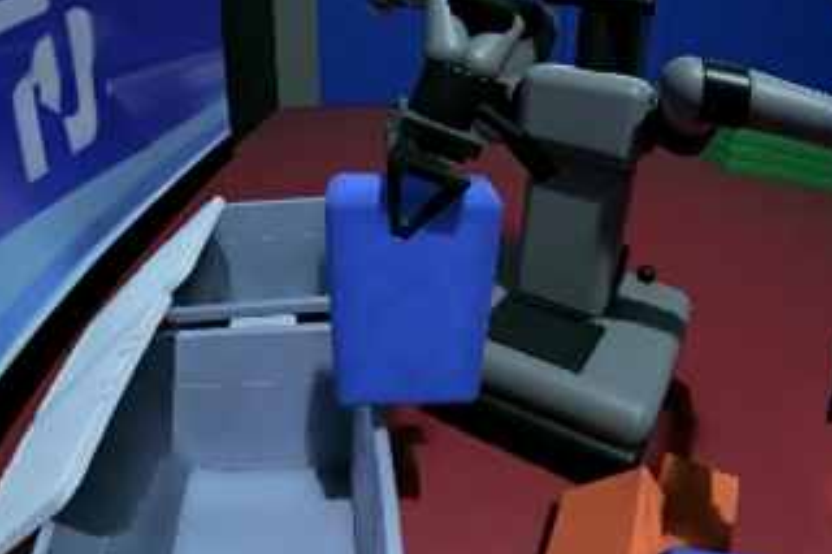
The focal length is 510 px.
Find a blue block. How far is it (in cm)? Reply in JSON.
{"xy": [391, 344], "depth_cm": 47.5}
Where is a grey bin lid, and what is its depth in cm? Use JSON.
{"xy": [9, 534], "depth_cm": 43.3}
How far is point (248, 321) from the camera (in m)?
0.78
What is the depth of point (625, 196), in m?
0.72
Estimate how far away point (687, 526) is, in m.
0.65
